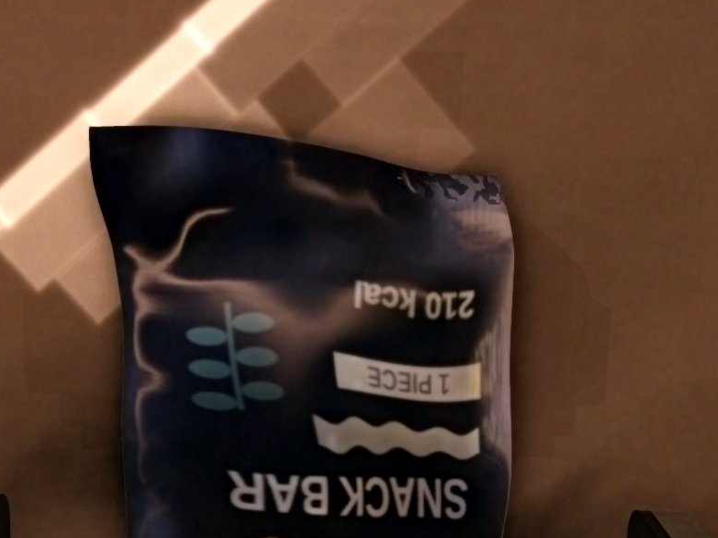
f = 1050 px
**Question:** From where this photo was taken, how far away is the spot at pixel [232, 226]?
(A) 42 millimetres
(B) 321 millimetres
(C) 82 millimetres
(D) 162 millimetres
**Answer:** D

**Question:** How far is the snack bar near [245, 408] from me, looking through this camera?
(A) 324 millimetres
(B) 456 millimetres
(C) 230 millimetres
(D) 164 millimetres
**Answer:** D

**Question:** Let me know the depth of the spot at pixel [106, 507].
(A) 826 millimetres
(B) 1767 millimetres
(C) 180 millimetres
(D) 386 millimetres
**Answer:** C

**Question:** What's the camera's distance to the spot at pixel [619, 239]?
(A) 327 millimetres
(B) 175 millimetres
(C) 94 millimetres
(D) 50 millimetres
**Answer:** B

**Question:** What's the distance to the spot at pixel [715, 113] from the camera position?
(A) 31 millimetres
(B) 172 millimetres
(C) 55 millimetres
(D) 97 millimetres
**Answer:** B

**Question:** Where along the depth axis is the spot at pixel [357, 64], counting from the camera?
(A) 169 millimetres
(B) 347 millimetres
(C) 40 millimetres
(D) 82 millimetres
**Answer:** A

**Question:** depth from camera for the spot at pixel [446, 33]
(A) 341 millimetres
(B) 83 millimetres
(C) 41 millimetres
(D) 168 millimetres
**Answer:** D

